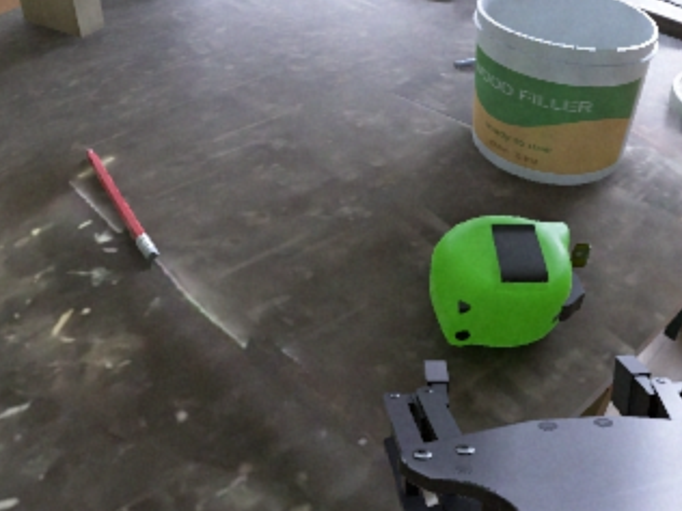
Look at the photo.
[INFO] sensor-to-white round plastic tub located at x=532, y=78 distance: 32 centimetres
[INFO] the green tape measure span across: 7 centimetres
